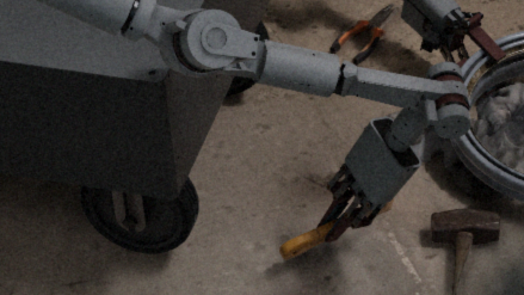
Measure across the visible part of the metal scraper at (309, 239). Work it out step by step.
Physical span ≈ 8.1 cm
Endpoints: (280, 254), (331, 228)
Span in the image = √((331 - 280)² + (254 - 228)²) = 57 px
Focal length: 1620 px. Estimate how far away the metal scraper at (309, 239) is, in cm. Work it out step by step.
Distance from the camera = focal length × physical span / span in the image = 1620 × 8.1 / 57 = 230.2 cm
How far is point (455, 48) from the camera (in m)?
2.52
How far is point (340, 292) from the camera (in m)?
2.28
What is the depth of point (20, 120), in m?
2.10
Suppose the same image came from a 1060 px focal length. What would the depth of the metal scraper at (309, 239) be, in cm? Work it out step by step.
Distance from the camera = focal length × physical span / span in the image = 1060 × 8.1 / 57 = 150.6 cm
